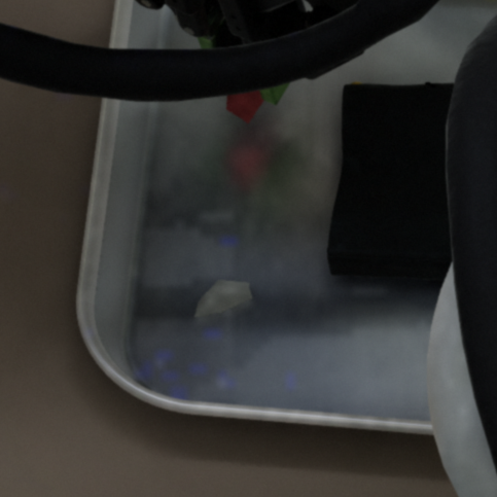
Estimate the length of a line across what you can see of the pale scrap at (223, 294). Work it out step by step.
Physical size ≈ 2.3 cm
Opposite edges: (196, 307), (249, 282)
Apparent size = √((249 − 196)² + (307 − 282)²) = 59 px
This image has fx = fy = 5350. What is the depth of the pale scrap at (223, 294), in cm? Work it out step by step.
Distance from the camera = focal length × physical size ÷ apparent size = 5350 × 2.3 ÷ 59 = 208.6 cm
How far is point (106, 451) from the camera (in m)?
1.996
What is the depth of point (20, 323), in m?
2.026
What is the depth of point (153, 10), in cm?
209.1
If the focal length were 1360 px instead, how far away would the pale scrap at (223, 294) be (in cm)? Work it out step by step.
Distance from the camera = focal length × physical size ÷ apparent size = 1360 × 2.3 ÷ 59 = 53.0 cm
